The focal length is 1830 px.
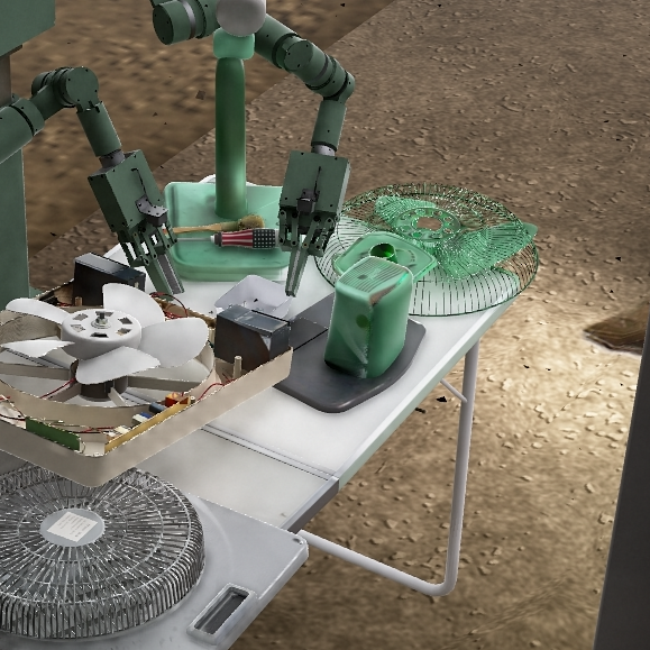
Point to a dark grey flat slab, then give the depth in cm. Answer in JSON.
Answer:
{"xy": [333, 394], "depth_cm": 265.0}

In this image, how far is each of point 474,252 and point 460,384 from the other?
1012mm

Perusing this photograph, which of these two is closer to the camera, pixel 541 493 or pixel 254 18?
pixel 254 18

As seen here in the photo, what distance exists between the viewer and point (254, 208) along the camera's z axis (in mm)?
3027

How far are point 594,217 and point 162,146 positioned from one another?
3.718ft

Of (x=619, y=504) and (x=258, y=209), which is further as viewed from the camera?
(x=258, y=209)

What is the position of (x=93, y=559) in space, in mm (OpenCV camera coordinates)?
(-277, 281, 2189)

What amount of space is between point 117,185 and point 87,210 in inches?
68.91

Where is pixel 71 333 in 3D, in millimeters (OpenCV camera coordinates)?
(-345, 12, 2488)

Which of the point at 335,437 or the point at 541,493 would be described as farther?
the point at 541,493

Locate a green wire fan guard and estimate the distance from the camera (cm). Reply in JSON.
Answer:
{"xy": [428, 238], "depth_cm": 291.7}

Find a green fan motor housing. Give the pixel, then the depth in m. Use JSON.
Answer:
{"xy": [351, 346], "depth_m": 2.669}

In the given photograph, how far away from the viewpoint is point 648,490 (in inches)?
68.16

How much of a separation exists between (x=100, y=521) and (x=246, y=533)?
191 millimetres

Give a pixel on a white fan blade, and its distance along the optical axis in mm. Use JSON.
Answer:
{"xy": [121, 355], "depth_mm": 2452}

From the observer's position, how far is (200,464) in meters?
2.526

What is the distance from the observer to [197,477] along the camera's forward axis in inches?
98.44

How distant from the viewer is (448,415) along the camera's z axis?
3794 mm

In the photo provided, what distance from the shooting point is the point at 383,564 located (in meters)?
3.372

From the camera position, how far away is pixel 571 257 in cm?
432.6

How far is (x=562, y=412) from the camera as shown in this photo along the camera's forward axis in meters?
3.820
